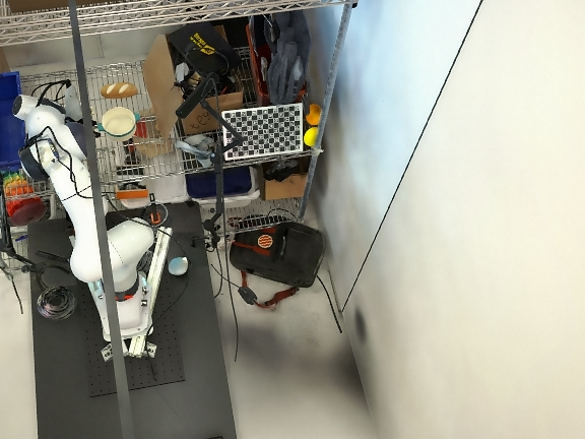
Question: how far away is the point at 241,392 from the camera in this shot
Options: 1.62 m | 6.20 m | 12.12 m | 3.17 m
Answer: 3.17 m

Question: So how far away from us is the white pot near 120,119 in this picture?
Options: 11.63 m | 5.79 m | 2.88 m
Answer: 2.88 m

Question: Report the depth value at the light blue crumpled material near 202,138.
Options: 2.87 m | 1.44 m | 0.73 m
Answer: 2.87 m

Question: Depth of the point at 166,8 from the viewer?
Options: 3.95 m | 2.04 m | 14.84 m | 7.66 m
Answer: 2.04 m

